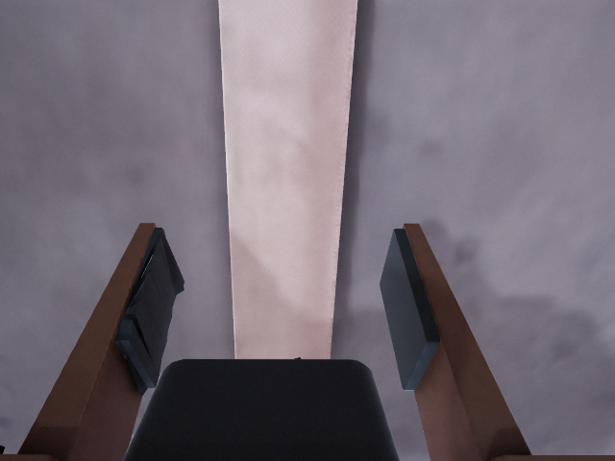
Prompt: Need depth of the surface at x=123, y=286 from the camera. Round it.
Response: 4 inches

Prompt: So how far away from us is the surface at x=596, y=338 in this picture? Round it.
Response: 7 inches

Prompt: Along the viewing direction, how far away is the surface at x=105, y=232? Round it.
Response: 6 inches

